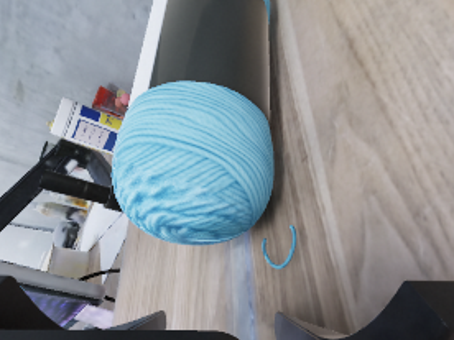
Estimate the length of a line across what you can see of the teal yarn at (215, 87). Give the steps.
Physical span: about 9.1 cm
Opposite edges: (133, 87), (269, 87)
Span in pixels = 269 - 133 = 136 px
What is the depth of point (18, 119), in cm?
101.7
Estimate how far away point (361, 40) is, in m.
0.171
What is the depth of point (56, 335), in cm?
3.6
